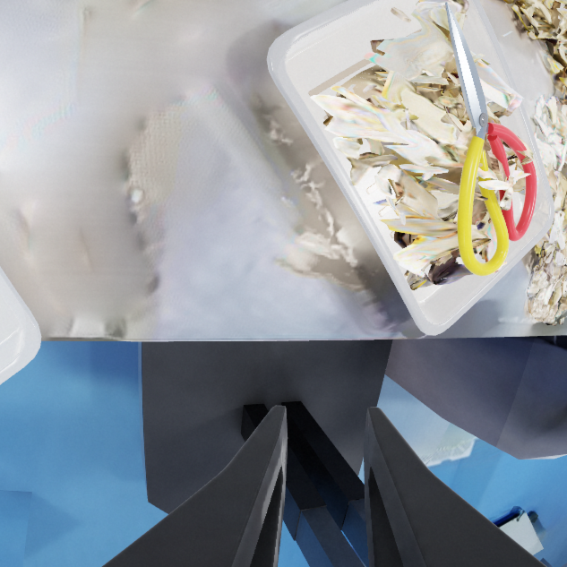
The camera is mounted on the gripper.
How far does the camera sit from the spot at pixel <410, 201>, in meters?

Roughly 0.27 m.

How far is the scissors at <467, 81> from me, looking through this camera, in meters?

Roughly 0.23 m.

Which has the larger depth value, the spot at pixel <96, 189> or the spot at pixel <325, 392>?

The spot at pixel <325, 392>.

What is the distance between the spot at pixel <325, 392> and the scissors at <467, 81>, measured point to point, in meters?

Roughly 0.90 m.

